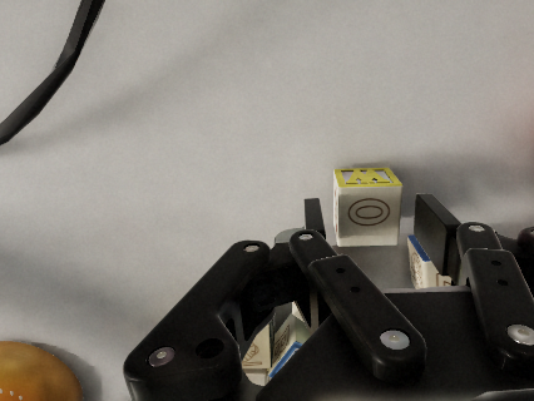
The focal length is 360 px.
### the cube seen at <377, 208>, width
I need it in centimeters. Just the number.
3.2

### Camera distance of the cube seen at <377, 208> in centimeters? Just the number.
16.6

